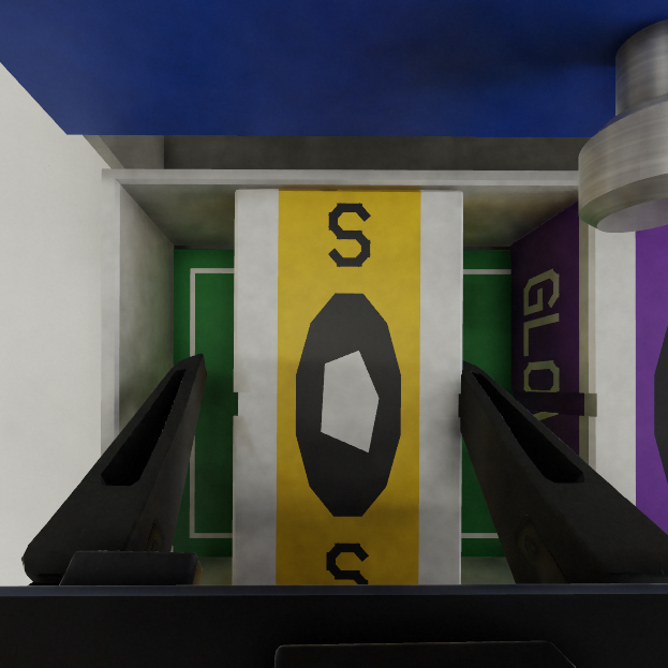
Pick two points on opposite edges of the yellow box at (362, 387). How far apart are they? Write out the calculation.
Physical size ≈ 6.7 cm
Endpoints: (233, 386), (460, 388)
Apparent size = √((460 - 233)² + (388 - 386)²) = 227 px
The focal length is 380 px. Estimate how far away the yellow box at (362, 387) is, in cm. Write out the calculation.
Distance from the camera = focal length · physical size / apparent size = 380 · 6.7 / 227 = 11.2 cm
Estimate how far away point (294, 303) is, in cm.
11.3
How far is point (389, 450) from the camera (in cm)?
11.3
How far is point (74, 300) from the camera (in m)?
0.176
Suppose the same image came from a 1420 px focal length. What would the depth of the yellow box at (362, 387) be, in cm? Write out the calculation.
Distance from the camera = focal length · physical size / apparent size = 1420 · 6.7 / 227 = 41.9 cm
